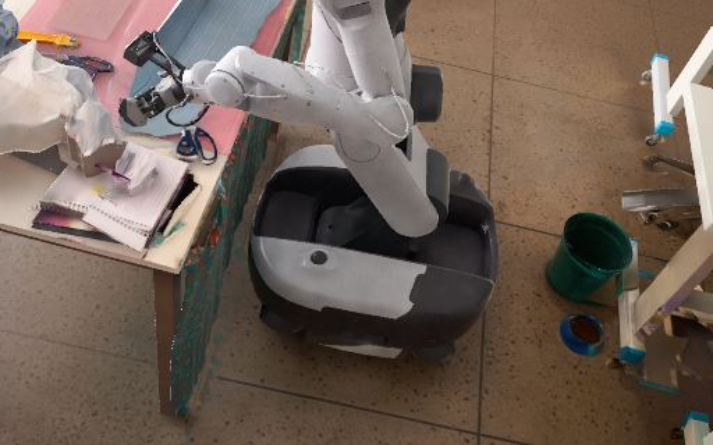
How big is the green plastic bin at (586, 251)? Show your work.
Real span ~ 29.5 cm
Edges: (551, 280), (619, 225)
Apparent span = sqrt((619 - 551)**2 + (280 - 225)**2) = 87 px
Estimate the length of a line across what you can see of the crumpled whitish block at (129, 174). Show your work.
Real span ~ 10.1 cm
Edges: (117, 188), (150, 153)
Apparent span = sqrt((150 - 117)**2 + (188 - 153)**2) = 48 px
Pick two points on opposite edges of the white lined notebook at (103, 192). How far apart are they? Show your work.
Real span ~ 22.9 cm
Edges: (58, 176), (168, 215)
Apparent span = sqrt((168 - 58)**2 + (215 - 176)**2) = 117 px
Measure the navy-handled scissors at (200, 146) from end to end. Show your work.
Real span ~ 8.4 cm
Edges: (179, 141), (217, 150)
Apparent span = sqrt((217 - 179)**2 + (150 - 141)**2) = 39 px
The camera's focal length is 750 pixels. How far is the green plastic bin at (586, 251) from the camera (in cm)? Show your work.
Depth = focal length * real span / apparent span = 750 * 29.5 / 87 = 254.3 cm
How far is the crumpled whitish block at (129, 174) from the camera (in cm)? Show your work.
Depth = focal length * real span / apparent span = 750 * 10.1 / 48 = 157.8 cm
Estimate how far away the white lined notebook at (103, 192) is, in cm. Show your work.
Depth = focal length * real span / apparent span = 750 * 22.9 / 117 = 146.8 cm
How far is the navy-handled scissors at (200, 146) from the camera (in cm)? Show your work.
Depth = focal length * real span / apparent span = 750 * 8.4 / 39 = 161.5 cm
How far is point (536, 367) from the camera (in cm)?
239.0
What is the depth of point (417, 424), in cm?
219.1
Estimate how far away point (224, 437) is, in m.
2.061
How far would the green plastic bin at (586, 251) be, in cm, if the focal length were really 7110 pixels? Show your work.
Depth = focal length * real span / apparent span = 7110 * 29.5 / 87 = 2410.9 cm
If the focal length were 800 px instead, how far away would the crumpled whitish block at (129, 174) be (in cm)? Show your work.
Depth = focal length * real span / apparent span = 800 * 10.1 / 48 = 168.3 cm
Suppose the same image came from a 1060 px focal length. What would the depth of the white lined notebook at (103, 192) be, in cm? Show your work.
Depth = focal length * real span / apparent span = 1060 * 22.9 / 117 = 207.5 cm
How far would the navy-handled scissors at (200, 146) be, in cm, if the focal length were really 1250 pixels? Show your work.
Depth = focal length * real span / apparent span = 1250 * 8.4 / 39 = 269.2 cm
